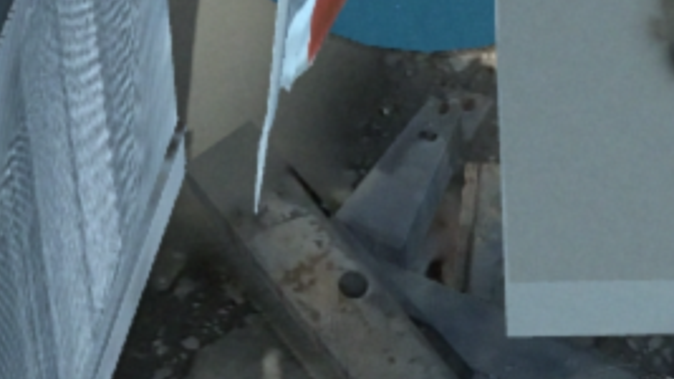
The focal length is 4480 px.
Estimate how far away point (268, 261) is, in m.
5.282
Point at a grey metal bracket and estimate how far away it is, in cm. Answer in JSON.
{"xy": [387, 195], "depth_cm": 537.5}
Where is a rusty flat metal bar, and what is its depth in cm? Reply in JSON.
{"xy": [339, 314], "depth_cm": 523.8}
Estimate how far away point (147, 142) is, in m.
5.278
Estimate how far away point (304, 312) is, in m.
5.243
